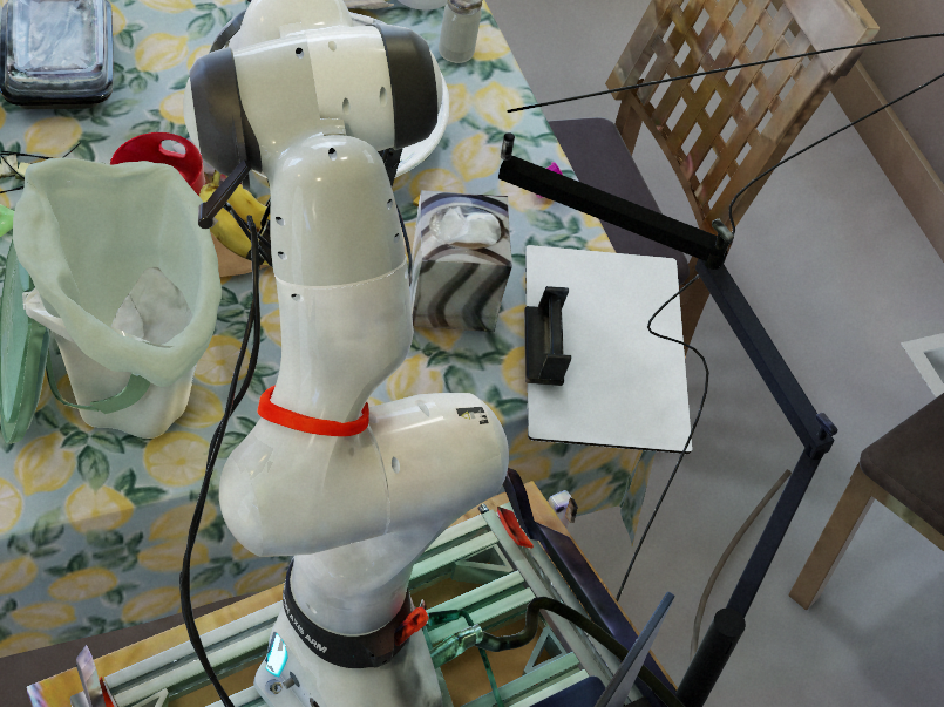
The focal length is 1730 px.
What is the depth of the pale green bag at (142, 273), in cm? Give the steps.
Physical span ≈ 21.5 cm
Opposite edges: (25, 269), (219, 276)
Apparent span = sqrt((219 - 25)^2 + (276 - 269)^2) = 194 px
Distance = focal length * physical span / apparent span = 1730 * 21.5 / 194 = 191.7 cm
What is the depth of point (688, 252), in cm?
188.7
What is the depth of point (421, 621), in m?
1.638
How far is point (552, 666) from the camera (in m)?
1.778
